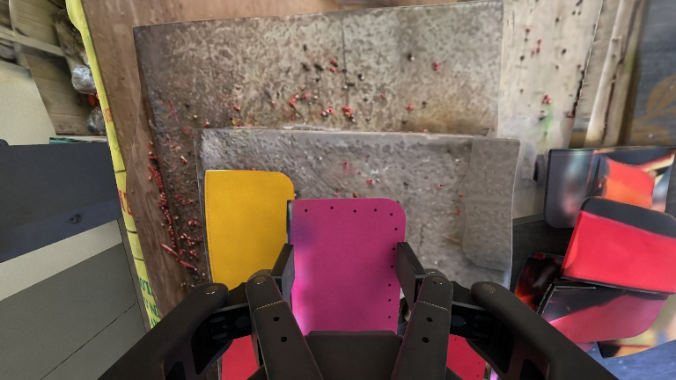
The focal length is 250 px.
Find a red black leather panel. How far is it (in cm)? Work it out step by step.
Location: (599, 256)
Endpoints: (616, 288), (631, 204)
Size in the image = sqrt((631 - 616)^2 + (288 - 204)^2) = 85 px
Physical size: about 7.1 cm
Distance = focal length * physical size / size in the image = 250 * 7.1 / 85 = 20.9 cm
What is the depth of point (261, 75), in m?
0.204
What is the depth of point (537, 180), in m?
0.248
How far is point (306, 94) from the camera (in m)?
0.206
